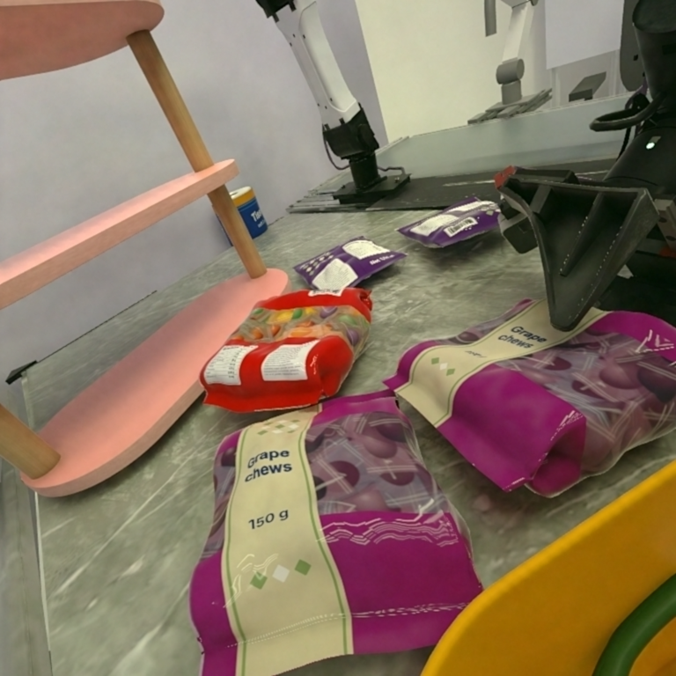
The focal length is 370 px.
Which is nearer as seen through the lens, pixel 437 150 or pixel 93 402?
pixel 93 402

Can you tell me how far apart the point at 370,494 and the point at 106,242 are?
0.302 meters

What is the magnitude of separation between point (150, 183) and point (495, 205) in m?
0.727

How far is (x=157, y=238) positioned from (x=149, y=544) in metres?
0.735

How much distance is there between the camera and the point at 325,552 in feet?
0.554

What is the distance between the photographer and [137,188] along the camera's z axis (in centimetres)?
81.5

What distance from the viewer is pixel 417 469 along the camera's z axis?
19.6 cm

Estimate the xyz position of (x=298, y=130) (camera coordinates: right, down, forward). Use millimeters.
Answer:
(-107, -565, 1018)

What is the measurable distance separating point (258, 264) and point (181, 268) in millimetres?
407

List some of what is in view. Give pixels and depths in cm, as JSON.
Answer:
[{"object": "flat purple candy bag", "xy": [356, 267], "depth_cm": 50.7}, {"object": "purple grape candy bag", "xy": [530, 400], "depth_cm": 19.2}]

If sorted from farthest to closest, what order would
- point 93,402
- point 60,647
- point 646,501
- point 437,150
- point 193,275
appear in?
point 437,150 → point 193,275 → point 93,402 → point 60,647 → point 646,501

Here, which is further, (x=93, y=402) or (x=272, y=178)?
(x=272, y=178)

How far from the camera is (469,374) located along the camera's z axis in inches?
8.98

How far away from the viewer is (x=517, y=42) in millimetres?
1051

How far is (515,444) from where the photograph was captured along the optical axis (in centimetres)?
18.8

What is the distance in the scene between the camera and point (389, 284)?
496 millimetres

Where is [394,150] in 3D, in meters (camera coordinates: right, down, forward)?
(0.176, -0.582, 1.157)

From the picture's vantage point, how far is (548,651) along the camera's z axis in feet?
0.380
